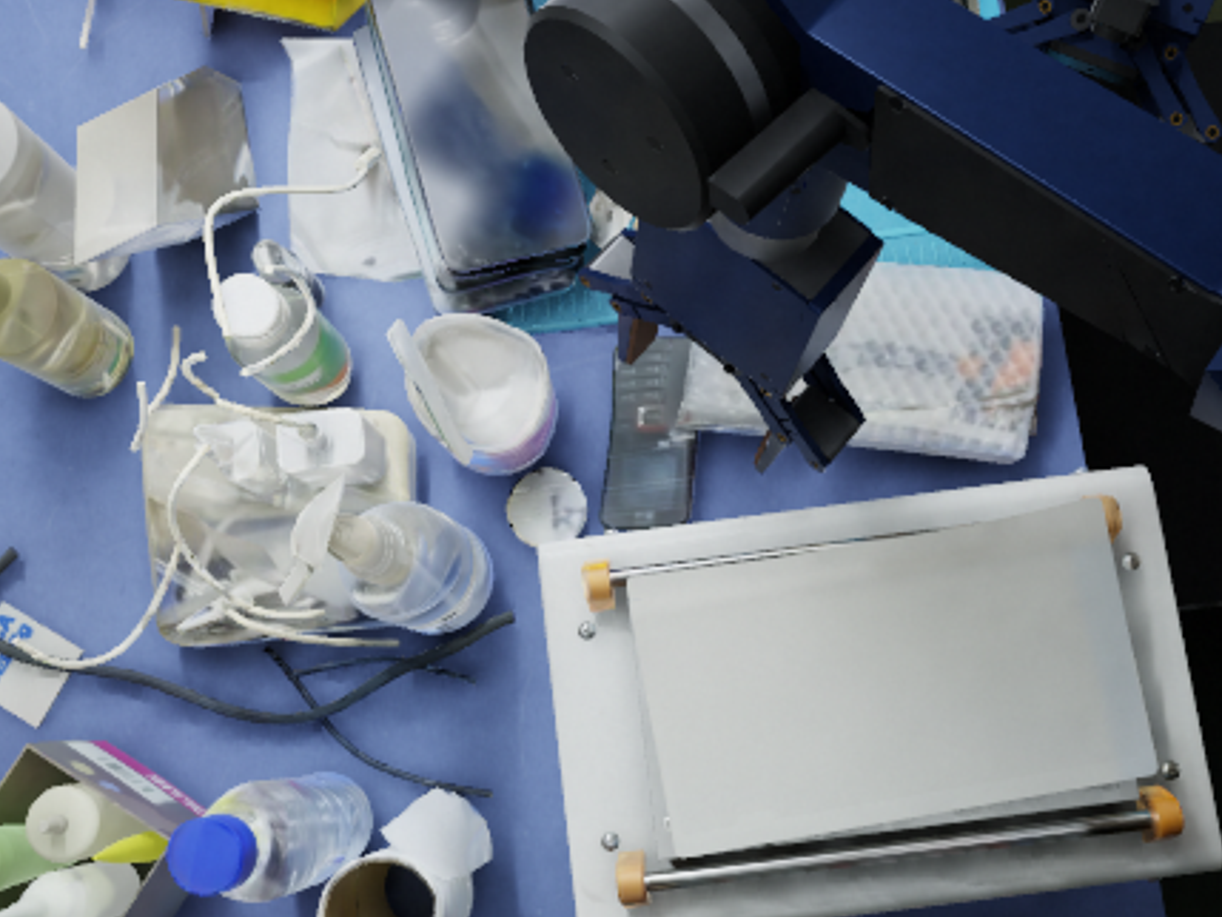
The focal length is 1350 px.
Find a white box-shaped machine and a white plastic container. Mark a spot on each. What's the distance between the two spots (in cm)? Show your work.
White box-shaped machine: at (608, 875), depth ≈ 58.9 cm
White plastic container: at (479, 371), depth ≈ 67.2 cm
Difference across the image ≈ 23.8 cm
Depth difference = 67.2 - 58.9 = 8.3 cm
Total distance = sqrt(difference across the image^2 + depth difference^2) = sqrt(23.8^2 + 8.3^2) = 25.2 cm
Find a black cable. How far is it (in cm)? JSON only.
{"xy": [374, 682], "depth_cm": 67.8}
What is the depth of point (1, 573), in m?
0.72
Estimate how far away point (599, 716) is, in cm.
60.1
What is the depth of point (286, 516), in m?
0.69
